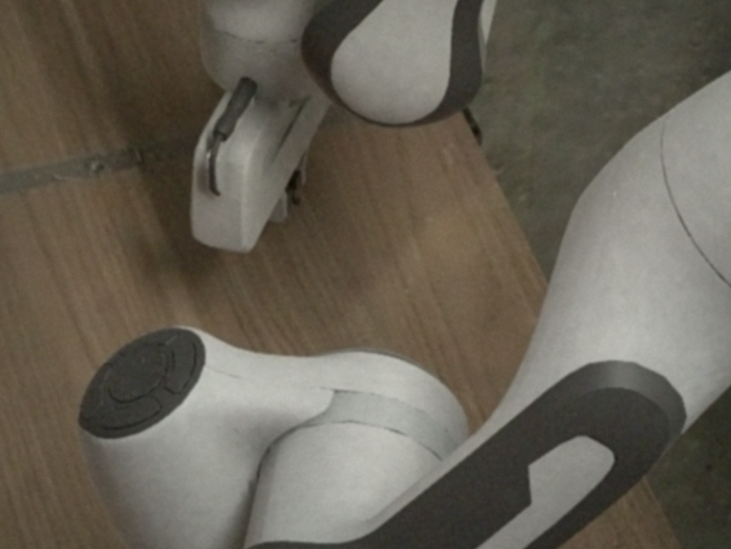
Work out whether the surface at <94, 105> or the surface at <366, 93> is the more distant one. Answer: The surface at <94, 105>
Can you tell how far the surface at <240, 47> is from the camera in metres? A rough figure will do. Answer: 2.0 metres
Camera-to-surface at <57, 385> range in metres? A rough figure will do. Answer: 2.0 metres
